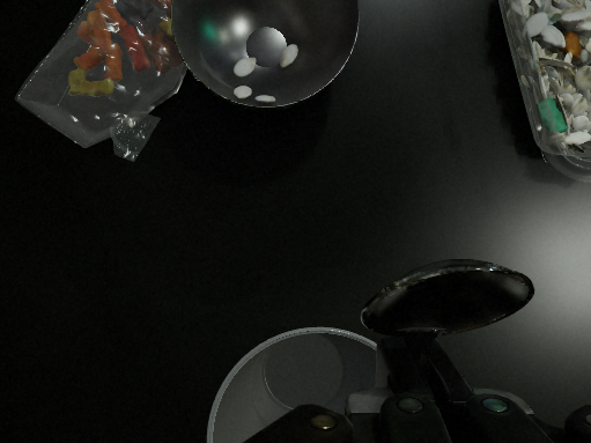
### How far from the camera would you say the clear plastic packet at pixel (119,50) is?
41.8 cm.

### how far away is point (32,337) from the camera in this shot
42.8 cm.

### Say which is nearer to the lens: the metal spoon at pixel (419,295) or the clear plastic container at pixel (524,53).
The metal spoon.

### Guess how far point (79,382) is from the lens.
42.7 cm.

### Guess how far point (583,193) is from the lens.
44.9 cm.

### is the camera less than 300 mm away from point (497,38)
No.

